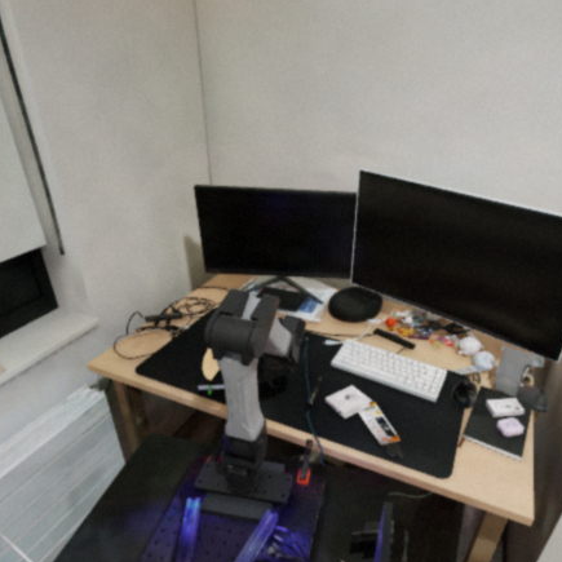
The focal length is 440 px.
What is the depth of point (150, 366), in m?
1.251
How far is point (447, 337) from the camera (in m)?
1.474
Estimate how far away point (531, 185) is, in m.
1.419
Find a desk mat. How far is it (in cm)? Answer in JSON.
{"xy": [288, 403], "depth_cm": 115.8}
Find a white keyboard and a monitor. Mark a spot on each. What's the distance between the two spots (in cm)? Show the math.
White keyboard: pixel (398, 371), depth ≈ 125.6 cm
Monitor: pixel (443, 255), depth ≈ 129.6 cm
Offset in the image plane ≈ 36.8 cm
Depth offset = 129.6 - 125.6 = 4.0 cm
Distance = sqrt(offset in the image plane^2 + depth offset^2) = sqrt(36.8^2 + 4.0^2) = 37.0 cm
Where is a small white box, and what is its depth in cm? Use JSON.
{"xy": [496, 410], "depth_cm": 115.1}
